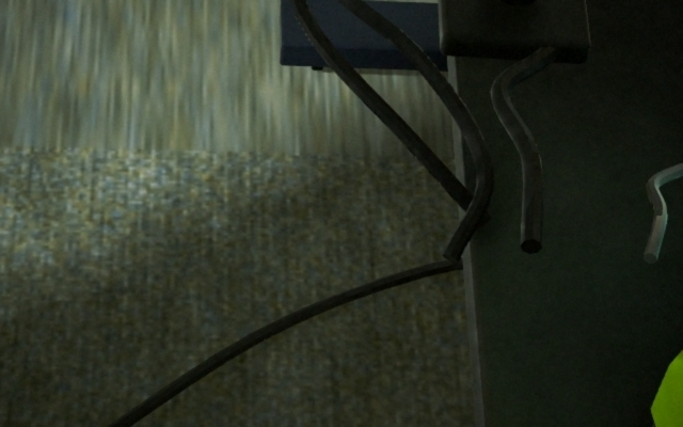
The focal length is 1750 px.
distance from camera to the spot at 567,179 - 2.1 feet
distance from camera to the spot at 120,301 - 4.8 feet
line length the spot at 438,151 to the spot at 177,247 - 0.9 feet
the spot at 181,119 z-depth - 5.3 feet
depth of the spot at 438,151 - 5.3 feet
depth of the spot at 177,247 - 5.0 feet
the spot at 181,119 → the spot at 567,179 length - 3.3 feet
